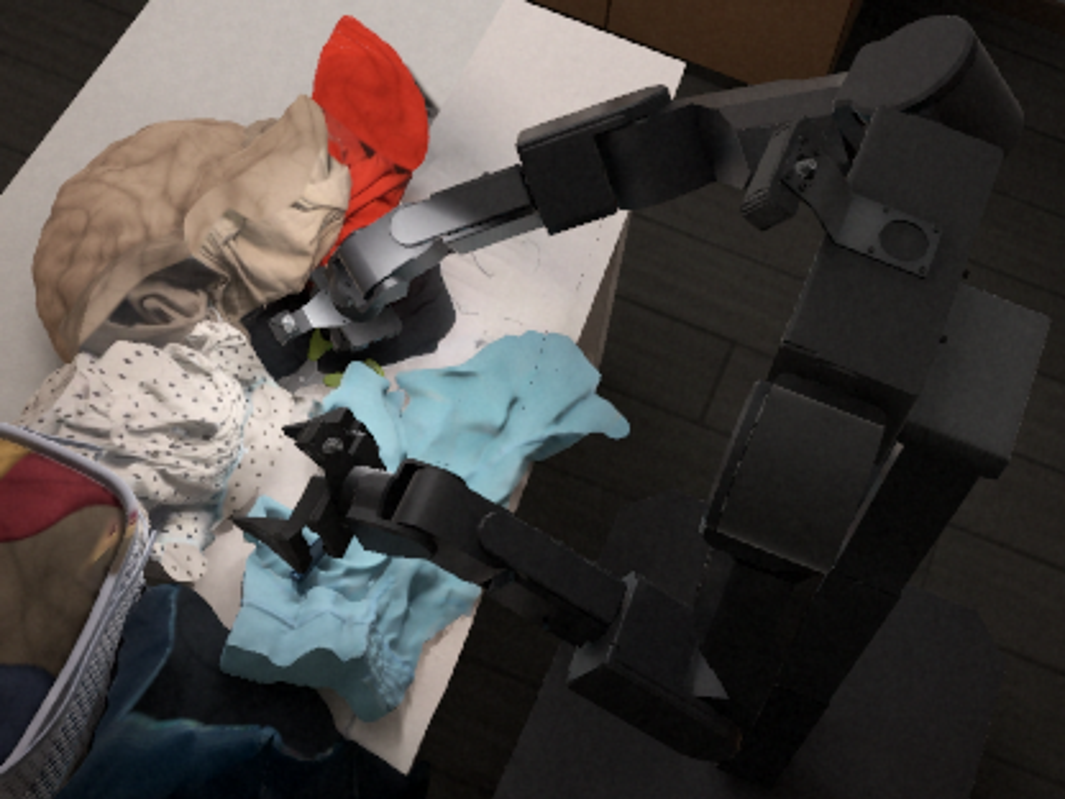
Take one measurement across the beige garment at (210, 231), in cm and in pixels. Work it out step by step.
True span ≈ 34.5 cm
Opposite edges: (31, 266), (347, 206)
Apparent span = √((347 − 31)² + (266 − 206)²) = 322 px
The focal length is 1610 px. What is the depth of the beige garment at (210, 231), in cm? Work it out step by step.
Depth = focal length × true span ÷ apparent span = 1610 × 34.5 ÷ 322 = 172.5 cm
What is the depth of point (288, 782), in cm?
159.9
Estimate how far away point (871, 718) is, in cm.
226.2
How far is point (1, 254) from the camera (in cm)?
187.5
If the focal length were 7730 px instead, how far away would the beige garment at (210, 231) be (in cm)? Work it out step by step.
Depth = focal length × true span ÷ apparent span = 7730 × 34.5 ÷ 322 = 828.2 cm
